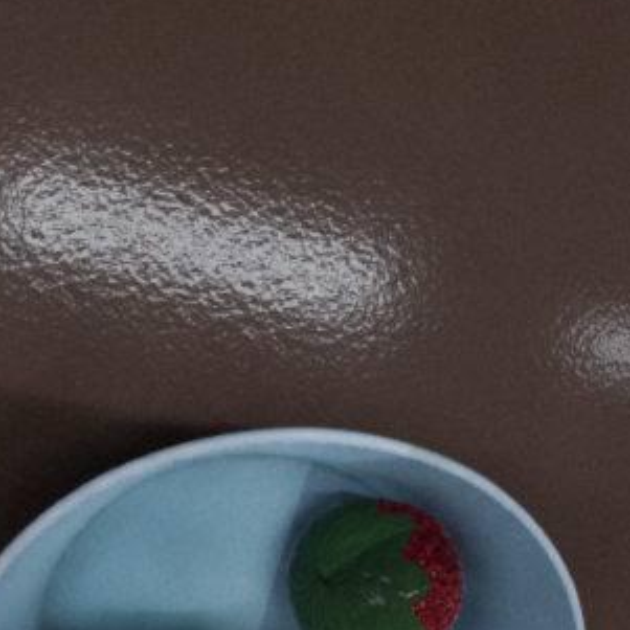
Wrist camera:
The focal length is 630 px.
checking depth order, the spot at pixel (513, 559) or the spot at pixel (419, 166) nearer the camera? -> The spot at pixel (513, 559)
Estimate the distance that separates the spot at pixel (231, 24) and the spot at pixel (155, 597). -> Approximately 12.5 cm
Kindly provide the distance between the spot at pixel (538, 72) and the spot at pixel (513, 559). -> Approximately 12.3 cm
What's the range from the camera to the spot at pixel (538, 72)? -> Approximately 15.3 cm
Looking at this photo, what's the depth of the spot at pixel (231, 24)? -> Approximately 13.1 cm
Please report the distance between the lens and the spot at pixel (245, 476). -> Approximately 12.7 cm
